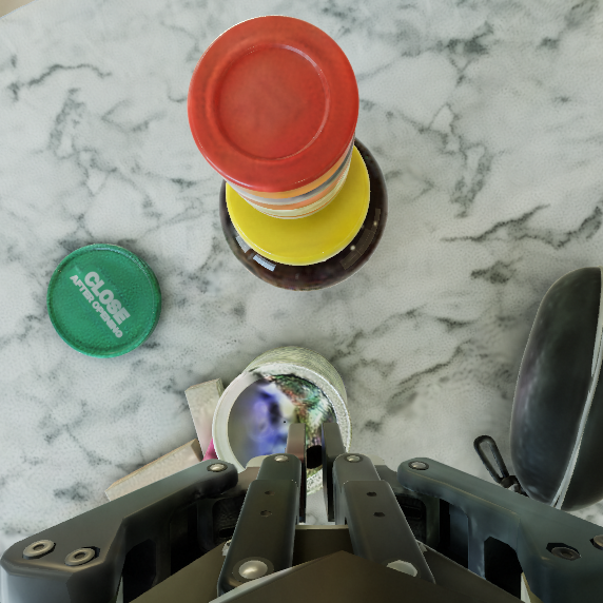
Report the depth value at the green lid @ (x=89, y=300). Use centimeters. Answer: Roughly 33.2 centimeters from the viewpoint.
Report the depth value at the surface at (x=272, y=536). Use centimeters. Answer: Roughly 8.6 centimeters from the viewpoint.
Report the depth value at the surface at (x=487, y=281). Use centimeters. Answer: Roughly 31.9 centimeters from the viewpoint.
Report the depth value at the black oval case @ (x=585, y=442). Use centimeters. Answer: Roughly 25.1 centimeters from the viewpoint.
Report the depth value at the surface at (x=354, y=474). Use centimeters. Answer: Roughly 12.2 centimeters from the viewpoint.
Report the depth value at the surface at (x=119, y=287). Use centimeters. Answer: Roughly 33.0 centimeters from the viewpoint.
